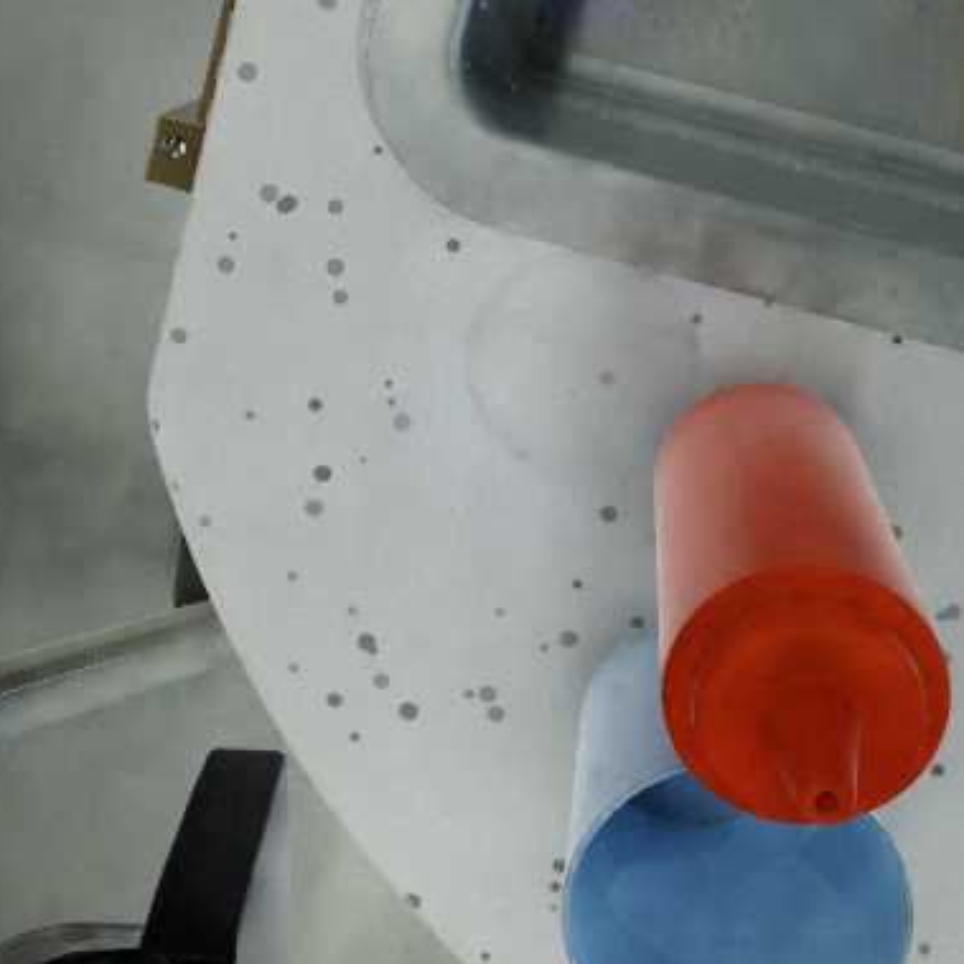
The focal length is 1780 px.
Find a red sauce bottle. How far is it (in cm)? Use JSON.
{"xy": [807, 637], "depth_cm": 20.9}
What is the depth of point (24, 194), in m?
0.874
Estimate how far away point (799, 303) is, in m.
0.292
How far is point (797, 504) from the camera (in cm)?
23.6
